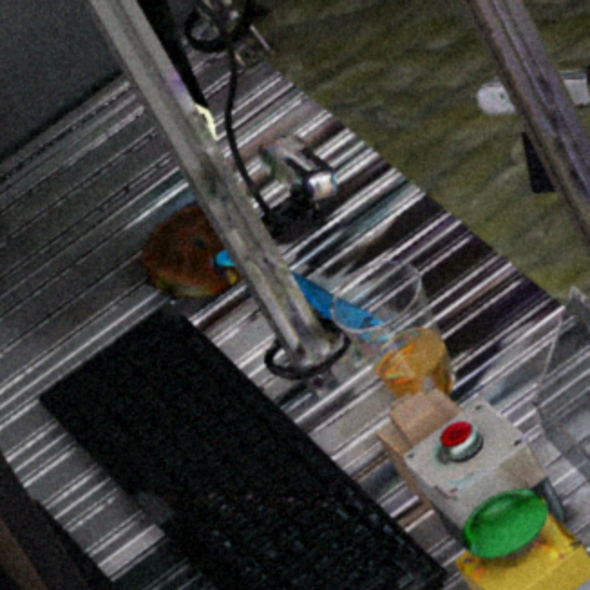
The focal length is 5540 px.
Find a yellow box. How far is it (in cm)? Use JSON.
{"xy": [514, 578], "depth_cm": 392.7}
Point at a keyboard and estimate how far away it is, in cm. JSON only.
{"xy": [201, 466], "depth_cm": 421.6}
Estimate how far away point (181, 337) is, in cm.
434.3
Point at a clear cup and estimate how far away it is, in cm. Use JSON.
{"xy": [379, 323], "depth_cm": 417.8}
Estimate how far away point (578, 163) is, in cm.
375.3
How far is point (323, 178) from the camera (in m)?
4.122
